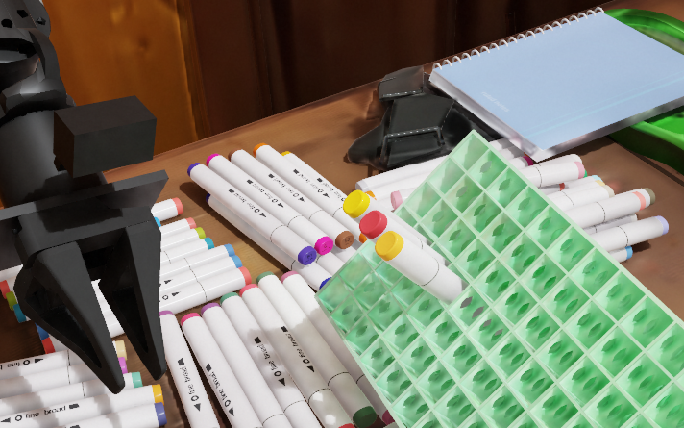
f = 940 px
Of the blue spiral notebook near <554, 114> and the spot at <196, 83>, which has the smaller depth?
the blue spiral notebook near <554, 114>
i need the depth for the spot at <66, 164>
[millimetres]
437 mm
How far into the scene is the spot at <43, 357>, counting from the camera, in millimetres?
606 mm
Identify whichever of the spot at <456, 222> and the spot at <645, 117> lies farther from the camera.
the spot at <645, 117>
how far apart the spot at <196, 83> and the blue spiral notebook near <554, 114>
[millimetres]
426 mm
the depth at the spot at <33, 179>, in millimetres?
493 mm
Any idea how far the spot at <456, 222> is from the spot at <43, 357>, in millimetres?
287 mm
Measure the spot at <66, 164> to the spot at <539, 159>, straight line. [millimetres]
435 mm
